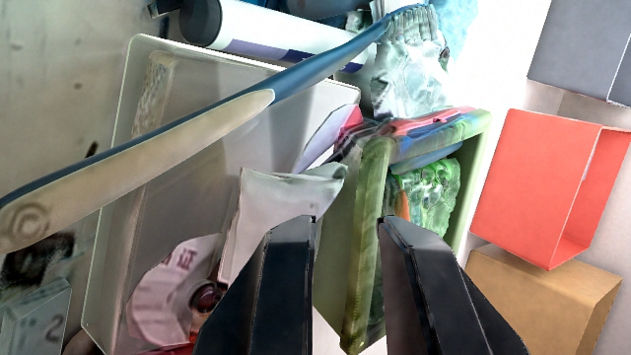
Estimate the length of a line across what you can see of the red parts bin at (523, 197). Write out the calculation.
Actual size: about 12.0 cm
Edges: (524, 260), (571, 118)
Size in pixels = sqrt((571 - 524)^2 + (260 - 118)^2) = 150 px
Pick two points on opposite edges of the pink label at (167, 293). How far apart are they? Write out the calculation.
Actual size: about 4.1 cm
Edges: (151, 344), (185, 239)
Size in pixels = sqrt((185 - 151)^2 + (344 - 239)^2) = 110 px
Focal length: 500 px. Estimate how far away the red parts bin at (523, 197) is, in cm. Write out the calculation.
Distance from the camera = focal length * actual size / size in pixels = 500 * 12.0 / 150 = 40.0 cm
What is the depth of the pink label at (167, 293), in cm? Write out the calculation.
Distance from the camera = focal length * actual size / size in pixels = 500 * 4.1 / 110 = 18.6 cm
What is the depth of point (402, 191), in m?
0.22
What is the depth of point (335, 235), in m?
0.23
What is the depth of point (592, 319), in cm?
50.6
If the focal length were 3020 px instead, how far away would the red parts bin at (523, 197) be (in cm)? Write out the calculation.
Distance from the camera = focal length * actual size / size in pixels = 3020 * 12.0 / 150 = 241.6 cm
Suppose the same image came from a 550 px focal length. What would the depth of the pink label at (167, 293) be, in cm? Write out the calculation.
Distance from the camera = focal length * actual size / size in pixels = 550 * 4.1 / 110 = 20.5 cm
